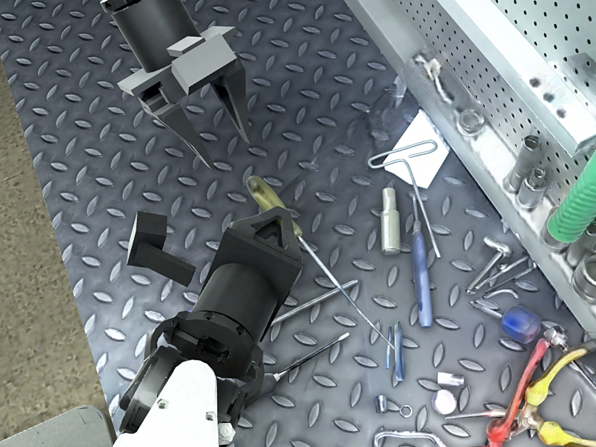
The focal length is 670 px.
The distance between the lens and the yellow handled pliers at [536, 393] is 0.63m.
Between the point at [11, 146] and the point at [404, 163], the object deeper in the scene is the point at [11, 146].
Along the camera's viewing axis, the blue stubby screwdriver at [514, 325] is 0.65m out.
